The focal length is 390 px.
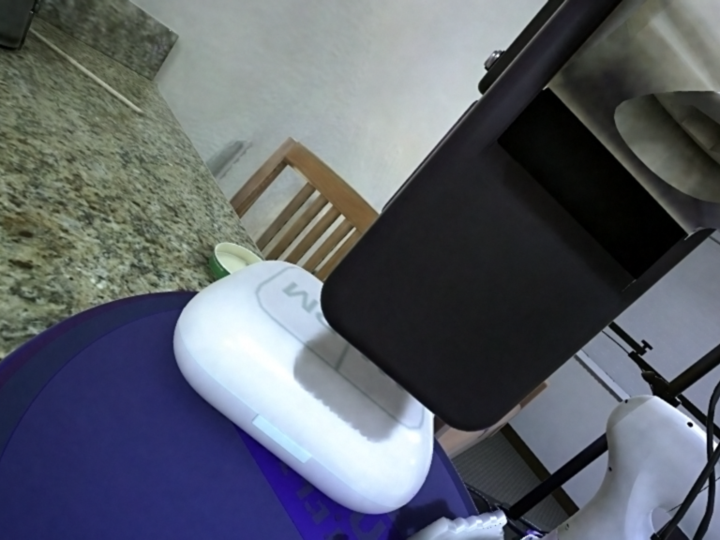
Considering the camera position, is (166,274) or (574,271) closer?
(574,271)

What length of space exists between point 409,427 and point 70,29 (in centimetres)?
92.7

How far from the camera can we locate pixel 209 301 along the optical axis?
0.241ft

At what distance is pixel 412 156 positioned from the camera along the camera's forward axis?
1.432 meters

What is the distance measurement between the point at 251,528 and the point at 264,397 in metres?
0.020

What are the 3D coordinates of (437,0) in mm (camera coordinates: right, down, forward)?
(213, -732, 1051)

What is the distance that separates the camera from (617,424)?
20.56 inches

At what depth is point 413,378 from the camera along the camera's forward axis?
0.120ft

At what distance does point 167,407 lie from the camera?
73 mm

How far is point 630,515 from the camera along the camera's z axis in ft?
1.566

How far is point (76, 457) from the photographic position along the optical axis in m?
0.058

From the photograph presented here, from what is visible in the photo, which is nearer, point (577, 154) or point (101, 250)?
point (577, 154)

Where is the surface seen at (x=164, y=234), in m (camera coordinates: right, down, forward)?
(-0.207, -0.038, 0.441)

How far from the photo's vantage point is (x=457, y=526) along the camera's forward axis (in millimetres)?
71

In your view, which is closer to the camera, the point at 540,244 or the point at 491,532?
the point at 540,244

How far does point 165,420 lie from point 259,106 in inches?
41.44

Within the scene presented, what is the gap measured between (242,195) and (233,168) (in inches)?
4.21
